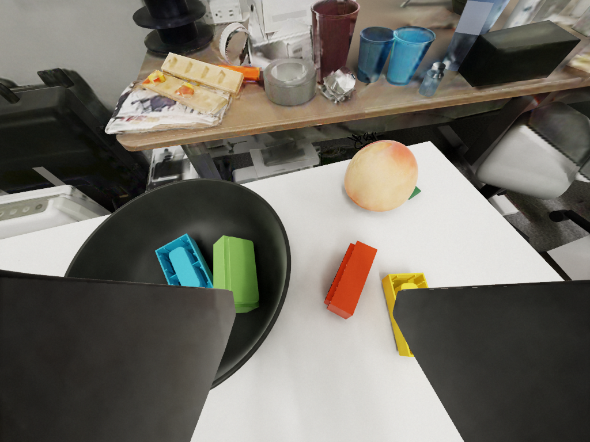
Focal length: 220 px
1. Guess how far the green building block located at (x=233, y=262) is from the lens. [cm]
18.4 centimeters
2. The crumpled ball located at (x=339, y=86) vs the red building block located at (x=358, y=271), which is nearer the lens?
the red building block
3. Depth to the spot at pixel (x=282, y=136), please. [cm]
126.8 centimeters
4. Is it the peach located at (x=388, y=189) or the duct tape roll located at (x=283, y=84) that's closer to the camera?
the peach
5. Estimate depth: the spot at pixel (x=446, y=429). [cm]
16.1 centimeters
